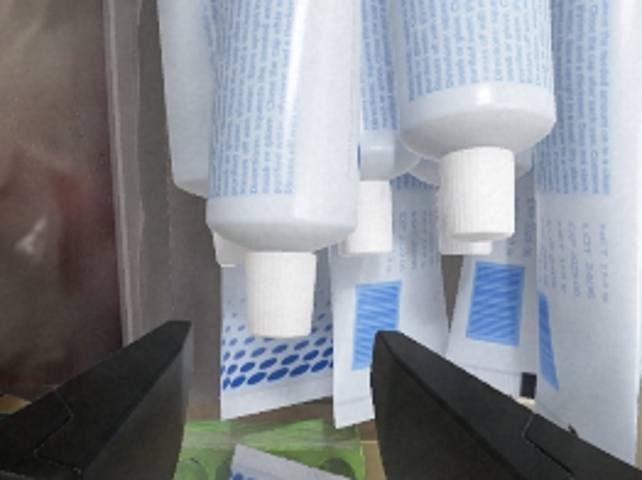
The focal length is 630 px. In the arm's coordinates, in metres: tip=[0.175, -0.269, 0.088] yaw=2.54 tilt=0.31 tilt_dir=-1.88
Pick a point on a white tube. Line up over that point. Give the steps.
White tube: pixel (290, 23)
Going straight down, the gripper lands at: (289, 322)
Gap right in the image: about -0.003 m
Gap up in the image: about 0.066 m
Image right, in the arm's axes = (cos(yaw), sin(yaw)) = (cos(2.54), sin(2.54)) = (-0.824, 0.566)
Image up, in the arm's axes = (-sin(yaw), cos(yaw)) = (-0.566, -0.824)
Move = gap right * image right + gap up * image up = -0.003 * (-0.824, 0.566) + 0.066 * (-0.566, -0.824) = (-0.035, -0.056) m
Goal = tip + move = (0.175, -0.269) + (-0.035, -0.056) = (0.140, -0.325) m
Distance to move = sqrt((-0.035)^2 + (-0.056)^2) = 0.066 m
Lined up before moving (within 0.02 m)? 0.066 >= 0.02, so no
